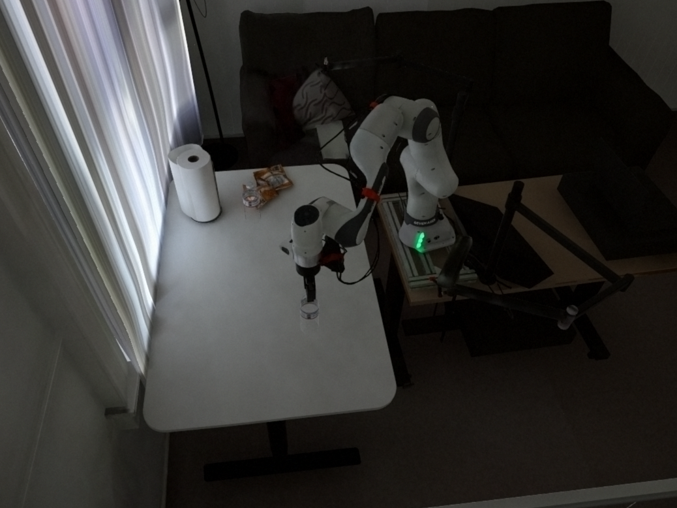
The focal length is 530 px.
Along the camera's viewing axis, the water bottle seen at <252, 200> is 7 feet out.
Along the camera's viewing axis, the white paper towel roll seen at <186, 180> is 6 feet out.
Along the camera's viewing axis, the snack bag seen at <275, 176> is 8 feet out.
